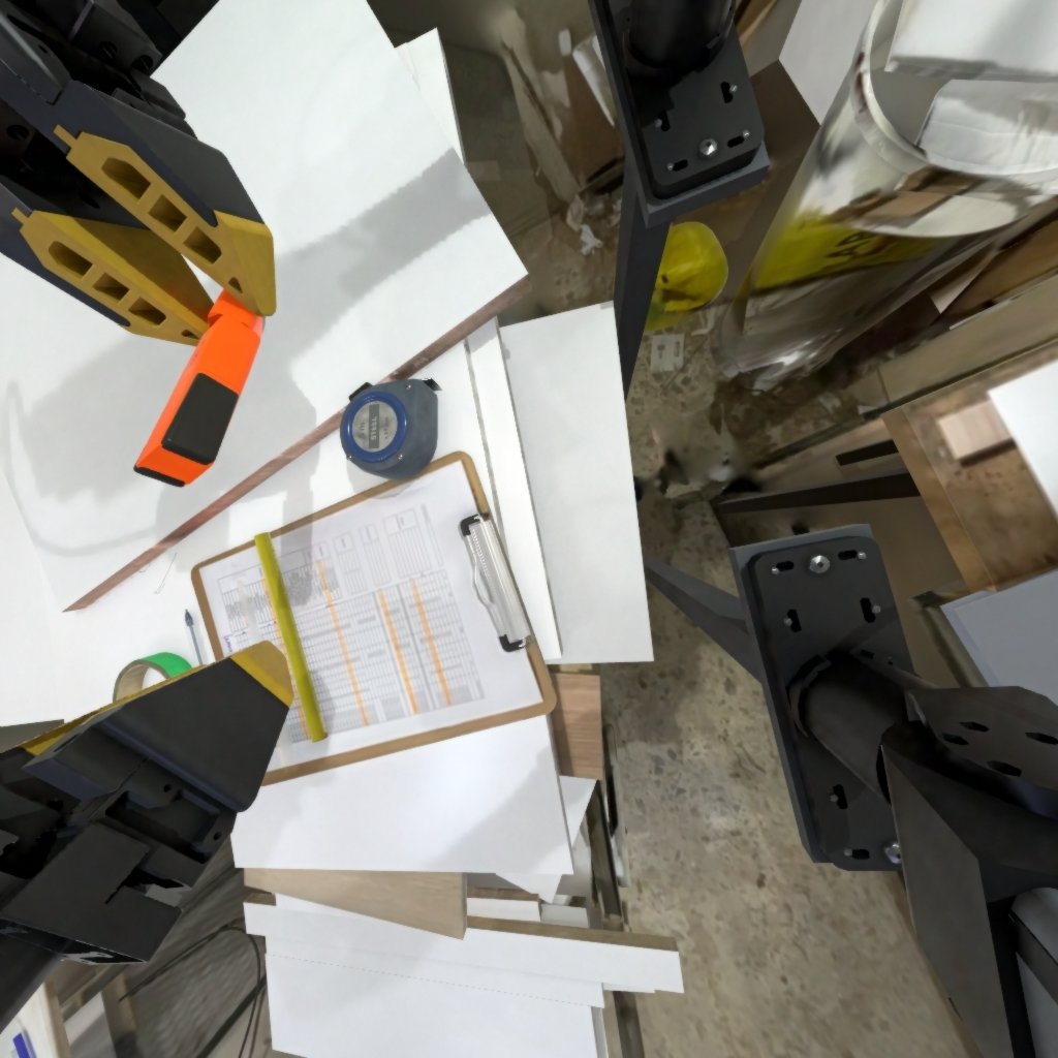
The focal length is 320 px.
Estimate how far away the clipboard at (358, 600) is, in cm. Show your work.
Actual size ≈ 23.0 cm
Endpoints: (325, 507), (411, 748)
Size in pixels = sqrt((411 - 325)^2 + (748 - 507)^2) = 256 px
Depth = focal length * actual size / size in pixels = 320 * 23.0 / 256 = 28.8 cm
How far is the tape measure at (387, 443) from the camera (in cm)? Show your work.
Actual size ≈ 7.3 cm
Endpoints: (385, 478), (393, 381)
Size in pixels = sqrt((393 - 385)^2 + (478 - 381)^2) = 97 px
Depth = focal length * actual size / size in pixels = 320 * 7.3 / 97 = 24.1 cm
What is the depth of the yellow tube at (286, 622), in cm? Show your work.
Actual size ≈ 20.0 cm
Endpoints: (261, 533), (320, 740)
Size in pixels = sqrt((320 - 261)^2 + (740 - 533)^2) = 215 px
Depth = focal length * actual size / size in pixels = 320 * 20.0 / 215 = 29.8 cm
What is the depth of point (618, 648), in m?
0.30
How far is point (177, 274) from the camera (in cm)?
16.2
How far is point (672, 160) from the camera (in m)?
0.22
